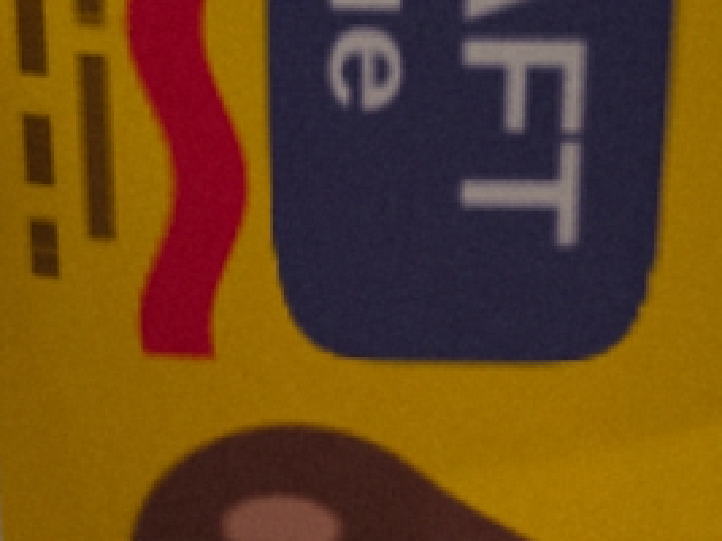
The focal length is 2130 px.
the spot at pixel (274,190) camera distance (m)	0.093
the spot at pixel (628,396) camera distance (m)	0.097
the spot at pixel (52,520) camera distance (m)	0.101
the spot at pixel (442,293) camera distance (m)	0.095
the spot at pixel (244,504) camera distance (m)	0.099
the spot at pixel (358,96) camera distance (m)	0.091
